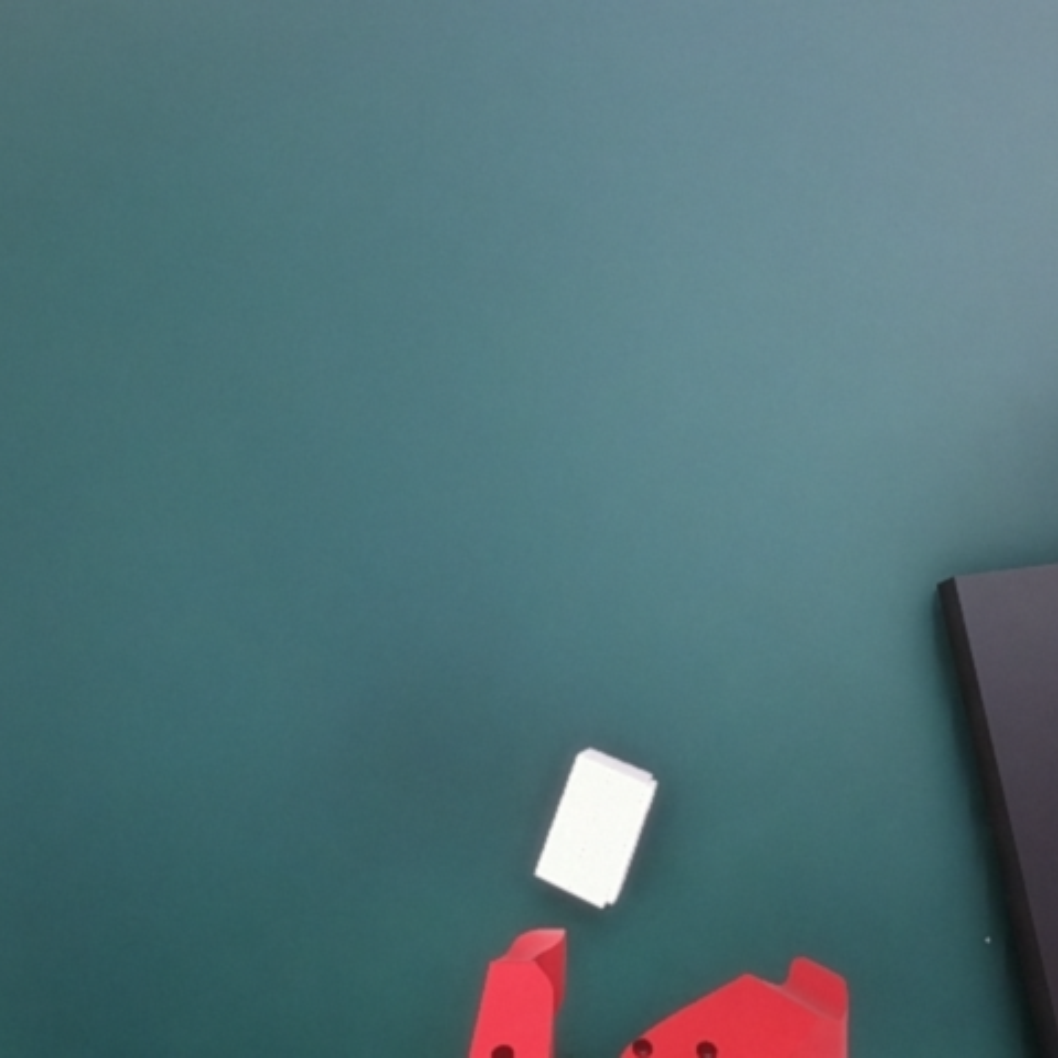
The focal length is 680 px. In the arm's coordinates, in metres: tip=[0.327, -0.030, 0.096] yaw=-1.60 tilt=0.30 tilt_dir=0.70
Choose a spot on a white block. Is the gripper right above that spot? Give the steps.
White block: at (609, 832)
Spot straight below the gripper: (654, 889)
Error right in the image ≈ -0.009 m
Error up in the image ≈ 0.017 m
Image right, in the arm's axes = (cos(yaw), sin(yaw)) = (cos(-1.60), sin(-1.60)) = (-0.029, -1.000)
Image up, in the arm's axes = (-sin(yaw), cos(yaw)) = (1.000, -0.029)
Move = error right * image right + error up * image up = -0.009 * (-0.029, -1.000) + 0.017 * (1.000, -0.029) = (0.017, 0.009) m
Goal = tip + move = (0.327, -0.030) + (0.017, 0.009) = (0.344, -0.021) m
Length of the move = sqrt(0.017^2 + 0.009^2) = 0.019 m
Lined up (within 0.02 m)? 0.019 < 0.02, so yes
